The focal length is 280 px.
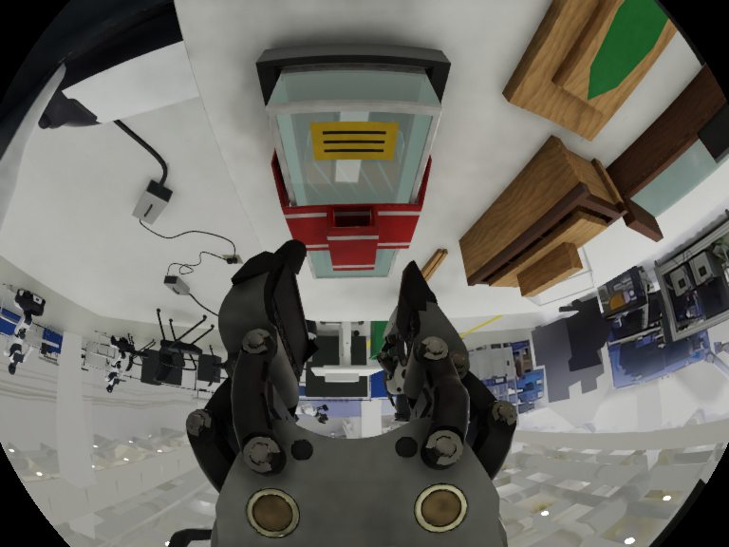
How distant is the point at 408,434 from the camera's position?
0.201 ft

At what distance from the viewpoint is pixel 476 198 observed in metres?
0.197

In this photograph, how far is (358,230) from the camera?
115 mm

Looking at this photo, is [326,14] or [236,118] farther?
[236,118]

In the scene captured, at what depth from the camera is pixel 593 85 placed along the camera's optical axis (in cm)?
7.9

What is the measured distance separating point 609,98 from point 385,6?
0.119 metres

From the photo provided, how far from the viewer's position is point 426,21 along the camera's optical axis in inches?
3.17

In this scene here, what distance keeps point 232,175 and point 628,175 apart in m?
0.285

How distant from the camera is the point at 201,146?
85.5 cm

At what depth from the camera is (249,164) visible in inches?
6.14

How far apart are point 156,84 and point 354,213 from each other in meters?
0.512

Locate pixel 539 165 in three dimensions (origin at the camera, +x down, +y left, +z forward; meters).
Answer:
(-0.070, -0.114, 0.146)

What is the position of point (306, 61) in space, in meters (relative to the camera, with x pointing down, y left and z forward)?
(-0.082, 0.023, 0.084)

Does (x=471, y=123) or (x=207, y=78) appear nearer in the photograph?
(x=207, y=78)

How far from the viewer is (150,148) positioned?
788mm

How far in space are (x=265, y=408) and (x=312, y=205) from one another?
8.7 cm

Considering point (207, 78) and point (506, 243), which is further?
point (506, 243)
